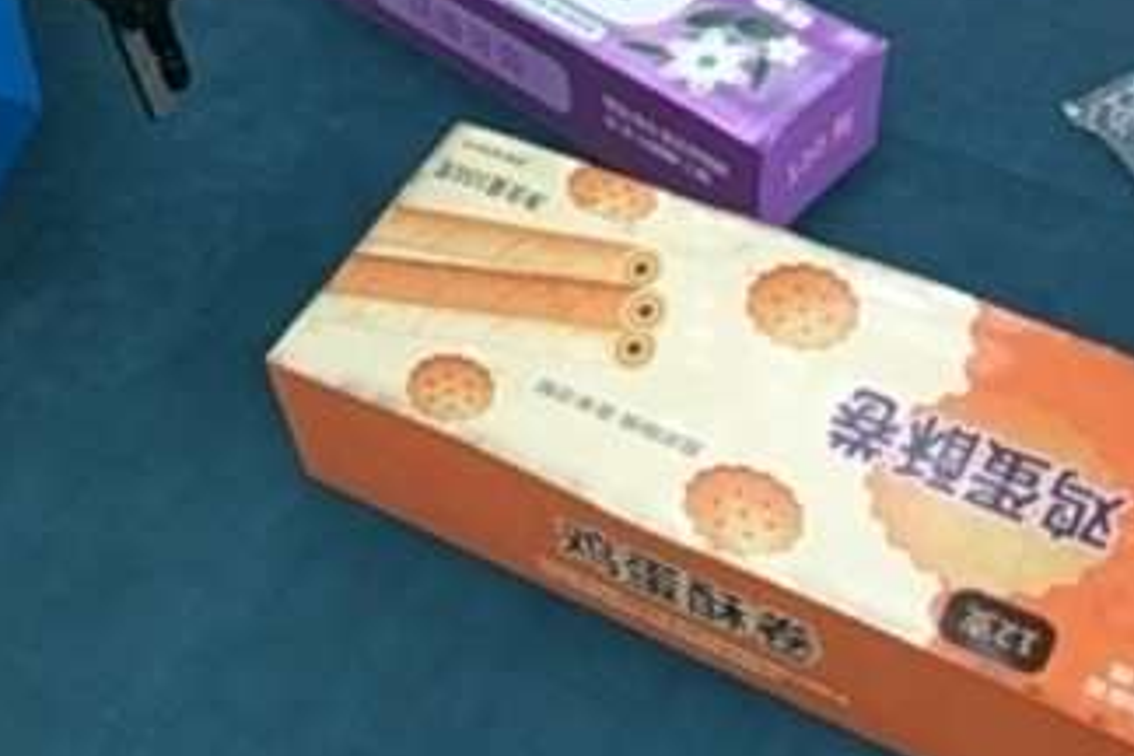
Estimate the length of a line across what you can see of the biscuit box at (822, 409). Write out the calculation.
Real size ≈ 10.2 cm
Edge pixels: (705, 661), (890, 266)
Size in pixels = √((890 − 705)² + (661 − 266)²) = 436 px
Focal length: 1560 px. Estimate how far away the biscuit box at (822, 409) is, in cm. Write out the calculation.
Distance from the camera = focal length × real size ÷ size in pixels = 1560 × 10.2 ÷ 436 = 36.5 cm
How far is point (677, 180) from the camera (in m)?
0.448
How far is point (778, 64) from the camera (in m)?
0.430
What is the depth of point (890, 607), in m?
0.317
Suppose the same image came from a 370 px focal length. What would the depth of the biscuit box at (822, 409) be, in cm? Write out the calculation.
Distance from the camera = focal length × real size ÷ size in pixels = 370 × 10.2 ÷ 436 = 8.7 cm
